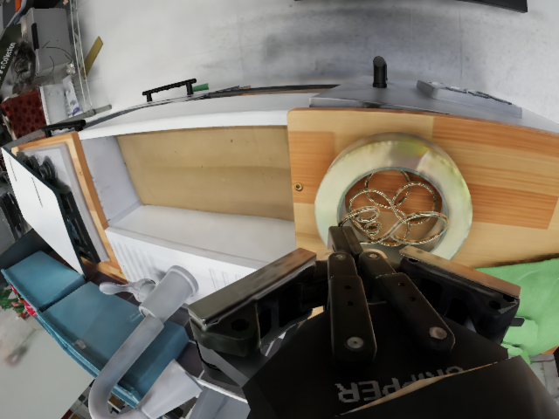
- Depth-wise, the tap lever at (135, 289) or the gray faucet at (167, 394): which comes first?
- The gray faucet.
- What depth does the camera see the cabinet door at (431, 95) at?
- 247 millimetres.
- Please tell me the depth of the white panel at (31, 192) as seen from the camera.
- 376 millimetres.
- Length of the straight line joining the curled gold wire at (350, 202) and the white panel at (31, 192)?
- 539 millimetres.
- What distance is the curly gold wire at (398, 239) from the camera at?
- 168 millimetres.
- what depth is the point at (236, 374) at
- 75 millimetres.
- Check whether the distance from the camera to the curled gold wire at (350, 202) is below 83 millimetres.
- No.
